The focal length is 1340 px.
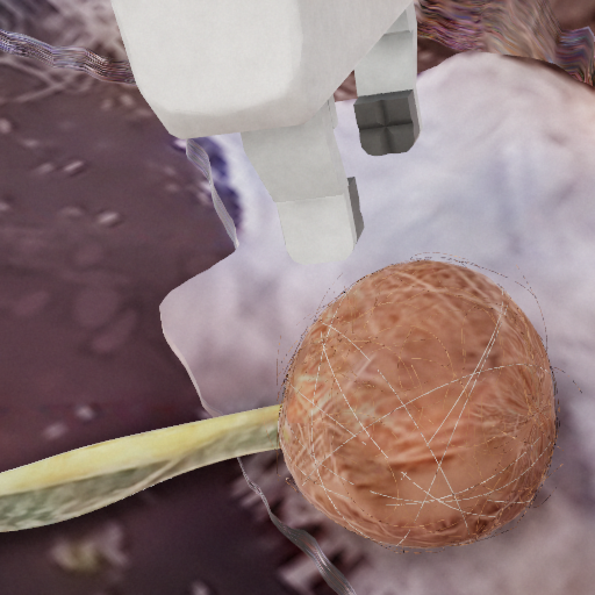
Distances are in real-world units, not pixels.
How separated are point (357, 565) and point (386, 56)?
161 millimetres

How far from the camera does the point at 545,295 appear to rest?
0.49 metres

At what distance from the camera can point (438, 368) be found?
15.15 inches

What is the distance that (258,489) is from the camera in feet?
1.53

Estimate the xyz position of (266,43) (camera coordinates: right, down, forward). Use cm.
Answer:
(-0.6, -5.2, 27.6)

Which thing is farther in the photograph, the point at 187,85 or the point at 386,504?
the point at 386,504

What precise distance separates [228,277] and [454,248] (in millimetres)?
91

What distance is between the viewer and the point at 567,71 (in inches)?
23.15

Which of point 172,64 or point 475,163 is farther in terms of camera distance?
point 475,163

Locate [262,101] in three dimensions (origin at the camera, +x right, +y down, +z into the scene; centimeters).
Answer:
(-0.7, -4.1, 28.1)

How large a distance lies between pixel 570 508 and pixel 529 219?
0.12m

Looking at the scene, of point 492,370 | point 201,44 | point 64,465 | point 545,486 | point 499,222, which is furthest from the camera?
point 499,222

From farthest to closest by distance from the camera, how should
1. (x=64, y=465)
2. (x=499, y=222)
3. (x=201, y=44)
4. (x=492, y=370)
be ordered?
1. (x=499, y=222)
2. (x=64, y=465)
3. (x=492, y=370)
4. (x=201, y=44)

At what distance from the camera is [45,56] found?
66.8 centimetres

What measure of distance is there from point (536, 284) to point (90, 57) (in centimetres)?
26.6

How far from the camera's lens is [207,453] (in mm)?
463

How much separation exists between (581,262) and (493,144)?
66 mm

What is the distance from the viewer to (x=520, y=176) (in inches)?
20.20

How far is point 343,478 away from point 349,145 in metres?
0.22

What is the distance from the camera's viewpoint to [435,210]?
1.733 ft

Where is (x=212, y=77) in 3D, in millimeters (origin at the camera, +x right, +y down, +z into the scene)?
(-18, -46, 281)

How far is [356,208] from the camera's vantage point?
34.6cm

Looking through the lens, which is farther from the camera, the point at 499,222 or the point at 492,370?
the point at 499,222
